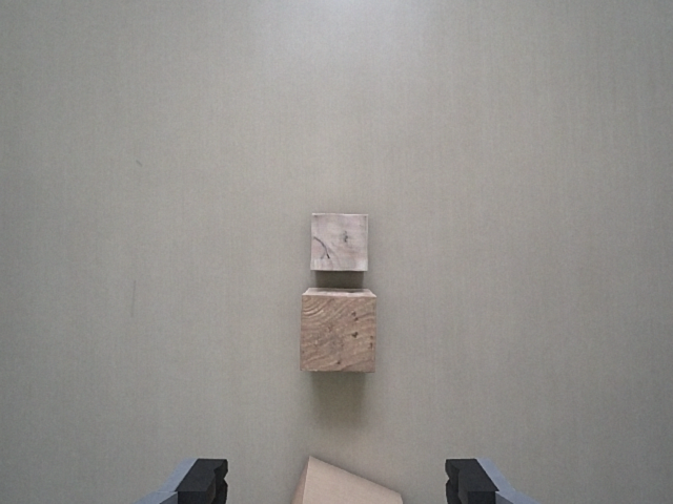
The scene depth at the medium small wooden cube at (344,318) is 7.3 inches.
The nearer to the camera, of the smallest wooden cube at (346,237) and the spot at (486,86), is the smallest wooden cube at (346,237).
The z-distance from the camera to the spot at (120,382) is 9.3 inches.
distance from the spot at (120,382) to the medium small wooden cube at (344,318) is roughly 7.9 inches
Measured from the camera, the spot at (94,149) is 9.5 inches away.
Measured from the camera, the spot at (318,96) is 9.5 inches away.
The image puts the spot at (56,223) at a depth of 9.5 inches.
